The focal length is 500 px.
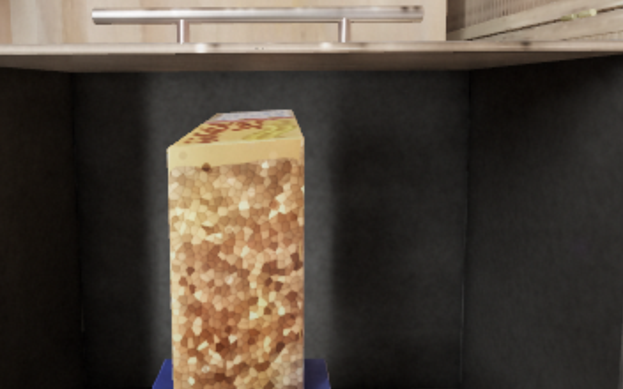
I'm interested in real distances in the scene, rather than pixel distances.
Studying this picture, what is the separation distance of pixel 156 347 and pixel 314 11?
313mm

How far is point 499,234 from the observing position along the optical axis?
1.175 feet

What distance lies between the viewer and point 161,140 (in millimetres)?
396

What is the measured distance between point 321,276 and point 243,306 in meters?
0.305

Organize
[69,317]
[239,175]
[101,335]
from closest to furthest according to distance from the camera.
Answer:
[239,175], [69,317], [101,335]

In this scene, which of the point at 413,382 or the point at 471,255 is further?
the point at 413,382

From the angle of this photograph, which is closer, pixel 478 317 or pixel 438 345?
pixel 478 317

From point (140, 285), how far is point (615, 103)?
361mm

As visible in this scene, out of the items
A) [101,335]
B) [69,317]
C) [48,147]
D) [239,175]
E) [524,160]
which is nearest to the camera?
[239,175]

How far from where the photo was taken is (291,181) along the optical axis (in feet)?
0.401

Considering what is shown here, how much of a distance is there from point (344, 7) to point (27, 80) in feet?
0.708

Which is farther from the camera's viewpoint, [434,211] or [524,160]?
[434,211]

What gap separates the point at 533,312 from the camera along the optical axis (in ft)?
1.039

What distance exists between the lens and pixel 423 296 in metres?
0.437

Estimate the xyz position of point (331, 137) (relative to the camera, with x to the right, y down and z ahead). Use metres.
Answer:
(0.016, -0.049, 0.402)

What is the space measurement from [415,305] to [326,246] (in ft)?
0.294

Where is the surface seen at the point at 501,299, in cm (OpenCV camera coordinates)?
(12.9, 6.9, 36.1)

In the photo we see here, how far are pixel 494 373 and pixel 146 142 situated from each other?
313mm

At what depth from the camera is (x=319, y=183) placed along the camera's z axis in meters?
0.410

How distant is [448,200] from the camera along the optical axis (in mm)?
419

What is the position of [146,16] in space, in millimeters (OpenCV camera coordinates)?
(-99, -107, 279)

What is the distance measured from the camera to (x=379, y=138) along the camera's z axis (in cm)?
40.4

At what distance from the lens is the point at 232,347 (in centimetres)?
13.0
